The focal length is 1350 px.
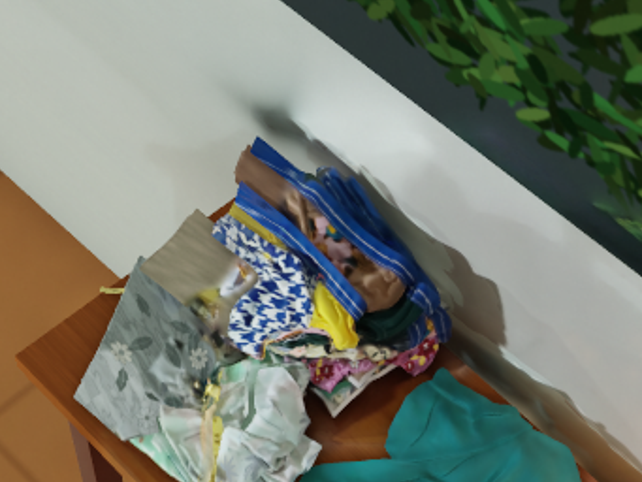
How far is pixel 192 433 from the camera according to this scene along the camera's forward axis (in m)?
1.68

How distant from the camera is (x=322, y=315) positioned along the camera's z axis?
1675 millimetres

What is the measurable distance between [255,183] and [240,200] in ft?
0.12

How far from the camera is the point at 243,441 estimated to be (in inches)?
65.38

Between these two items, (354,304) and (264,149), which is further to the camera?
(264,149)

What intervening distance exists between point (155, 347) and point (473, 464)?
1.427 ft

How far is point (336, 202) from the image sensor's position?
5.730 feet

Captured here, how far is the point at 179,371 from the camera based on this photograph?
172.8 centimetres

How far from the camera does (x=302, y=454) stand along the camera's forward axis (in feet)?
5.55

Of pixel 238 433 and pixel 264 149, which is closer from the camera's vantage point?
pixel 238 433

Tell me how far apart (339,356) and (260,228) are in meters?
0.19

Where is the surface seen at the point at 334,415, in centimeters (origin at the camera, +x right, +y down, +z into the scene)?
(1.7, 22.3, 172.3)

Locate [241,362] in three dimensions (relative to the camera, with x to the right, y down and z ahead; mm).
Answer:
(-102, 157, 1746)

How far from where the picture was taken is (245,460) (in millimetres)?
1665

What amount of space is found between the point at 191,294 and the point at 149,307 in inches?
2.37

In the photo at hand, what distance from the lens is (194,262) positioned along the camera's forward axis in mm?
1764
